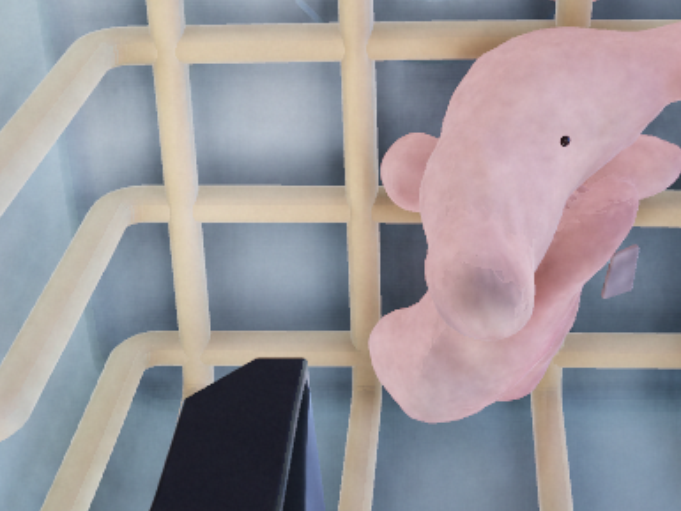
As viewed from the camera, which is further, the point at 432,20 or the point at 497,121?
the point at 432,20

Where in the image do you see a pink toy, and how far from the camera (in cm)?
(506, 264), 15.4 cm

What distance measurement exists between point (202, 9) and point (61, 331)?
5.0cm

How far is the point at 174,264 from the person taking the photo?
19.8 centimetres

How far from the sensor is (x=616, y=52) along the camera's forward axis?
162 millimetres

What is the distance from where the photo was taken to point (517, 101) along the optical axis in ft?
0.53

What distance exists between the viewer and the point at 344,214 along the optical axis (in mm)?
192

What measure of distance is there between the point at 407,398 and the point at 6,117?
0.220 ft

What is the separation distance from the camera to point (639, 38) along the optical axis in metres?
0.16

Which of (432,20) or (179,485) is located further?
(432,20)

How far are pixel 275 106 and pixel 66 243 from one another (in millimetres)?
38

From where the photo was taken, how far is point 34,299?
0.19m

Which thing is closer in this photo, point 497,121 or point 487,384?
point 497,121

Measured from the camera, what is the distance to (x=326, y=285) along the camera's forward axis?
0.684ft

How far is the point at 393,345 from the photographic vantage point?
0.19 m

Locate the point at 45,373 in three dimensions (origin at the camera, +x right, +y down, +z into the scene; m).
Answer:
(-0.035, 0.014, 0.159)

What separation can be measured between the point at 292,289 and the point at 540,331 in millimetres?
46

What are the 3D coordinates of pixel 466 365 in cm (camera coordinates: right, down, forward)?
(1.7, 1.5, 18.1)
